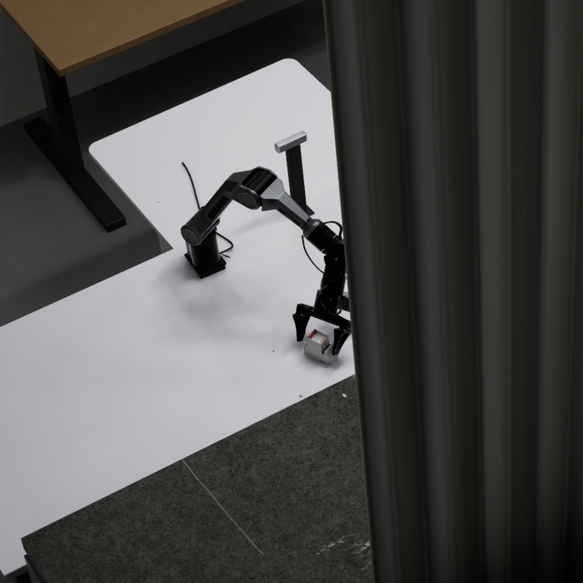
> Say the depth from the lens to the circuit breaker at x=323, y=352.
14.7 feet
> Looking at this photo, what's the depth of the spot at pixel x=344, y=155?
9.7 feet
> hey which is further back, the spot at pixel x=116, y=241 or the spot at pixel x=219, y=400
The spot at pixel x=116, y=241
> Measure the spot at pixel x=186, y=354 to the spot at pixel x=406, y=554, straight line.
3.4 feet
